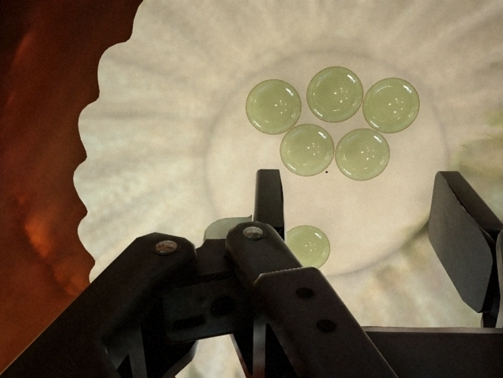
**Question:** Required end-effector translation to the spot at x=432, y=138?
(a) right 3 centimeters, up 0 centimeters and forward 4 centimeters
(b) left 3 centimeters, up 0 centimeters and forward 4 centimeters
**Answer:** (a) right 3 centimeters, up 0 centimeters and forward 4 centimeters

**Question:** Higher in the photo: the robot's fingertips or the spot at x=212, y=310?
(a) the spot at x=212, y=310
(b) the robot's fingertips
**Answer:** (b) the robot's fingertips

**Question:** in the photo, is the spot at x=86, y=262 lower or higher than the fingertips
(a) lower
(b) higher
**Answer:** (a) lower

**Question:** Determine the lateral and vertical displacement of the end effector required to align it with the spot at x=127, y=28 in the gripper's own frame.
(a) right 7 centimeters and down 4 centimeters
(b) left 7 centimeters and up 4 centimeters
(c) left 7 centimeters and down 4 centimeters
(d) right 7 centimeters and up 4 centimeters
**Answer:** (b) left 7 centimeters and up 4 centimeters

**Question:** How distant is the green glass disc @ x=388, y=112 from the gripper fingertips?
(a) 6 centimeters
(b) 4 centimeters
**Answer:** (b) 4 centimeters

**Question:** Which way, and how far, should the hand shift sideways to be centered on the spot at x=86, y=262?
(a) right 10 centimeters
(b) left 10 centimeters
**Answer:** (b) left 10 centimeters

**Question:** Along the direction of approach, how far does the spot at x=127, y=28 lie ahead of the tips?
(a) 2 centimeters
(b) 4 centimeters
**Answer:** (b) 4 centimeters

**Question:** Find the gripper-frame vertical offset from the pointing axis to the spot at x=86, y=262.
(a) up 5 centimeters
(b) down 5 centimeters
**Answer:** (b) down 5 centimeters

